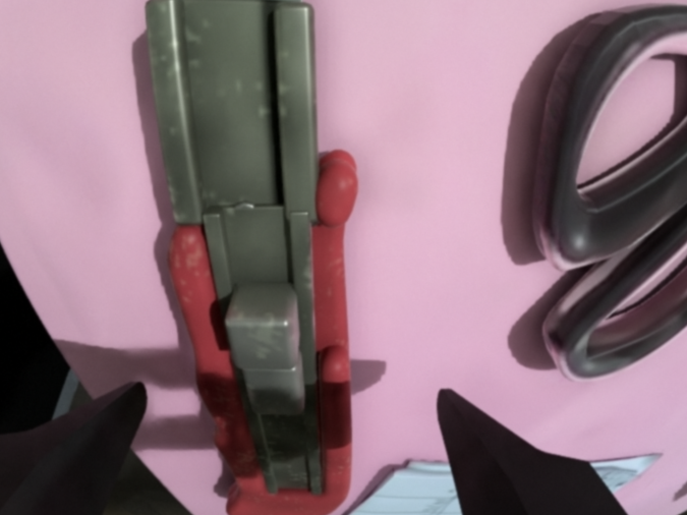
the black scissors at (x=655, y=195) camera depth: 2 inches
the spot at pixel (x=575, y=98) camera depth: 2 inches
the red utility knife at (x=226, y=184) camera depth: 2 inches
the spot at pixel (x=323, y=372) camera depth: 3 inches
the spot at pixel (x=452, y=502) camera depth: 5 inches
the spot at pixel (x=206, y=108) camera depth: 2 inches
